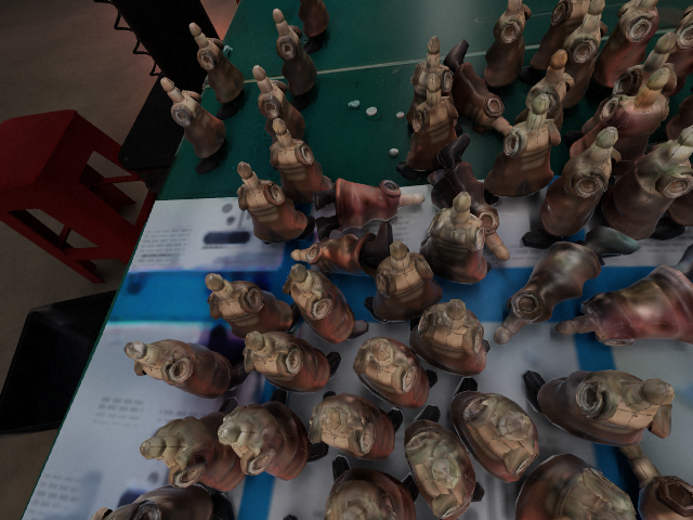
Which is closer to where the photo was taken from, the point at (405,278) or the point at (622,177)?
point at (405,278)

Which is closer to where the photo was taken from, the point at (13,208) or the point at (373,21)?
point at (373,21)

Which is closer to where the photo was taken from, the point at (680,99) or the point at (177,429)?
point at (177,429)

